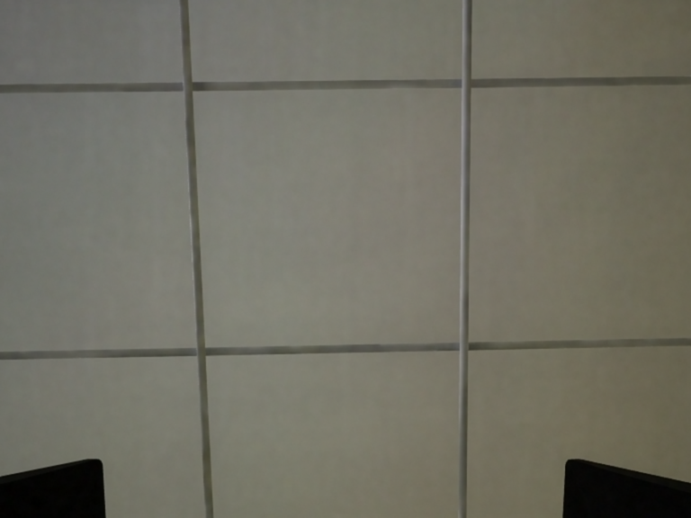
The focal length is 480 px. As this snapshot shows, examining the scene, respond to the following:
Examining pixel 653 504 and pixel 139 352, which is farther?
pixel 139 352

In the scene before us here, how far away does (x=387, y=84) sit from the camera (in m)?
0.089

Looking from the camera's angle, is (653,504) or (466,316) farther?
(466,316)

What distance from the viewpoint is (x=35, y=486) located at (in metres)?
0.074

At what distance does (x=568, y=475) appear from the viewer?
0.092m

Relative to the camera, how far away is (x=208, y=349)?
94mm

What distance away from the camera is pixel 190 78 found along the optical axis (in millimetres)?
87

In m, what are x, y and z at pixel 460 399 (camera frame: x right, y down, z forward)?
(0.022, 0.028, 0.095)

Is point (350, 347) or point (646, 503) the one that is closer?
point (646, 503)

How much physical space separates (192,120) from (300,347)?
0.047 metres

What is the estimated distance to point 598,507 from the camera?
0.081m

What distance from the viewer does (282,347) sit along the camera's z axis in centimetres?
9.4

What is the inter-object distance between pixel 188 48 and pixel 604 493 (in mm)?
104

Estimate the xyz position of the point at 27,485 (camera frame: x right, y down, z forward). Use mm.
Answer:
(-47, 34, 72)

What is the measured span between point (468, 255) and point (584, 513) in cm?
5.0

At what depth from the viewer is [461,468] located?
0.096m

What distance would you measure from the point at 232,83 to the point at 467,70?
0.043 m
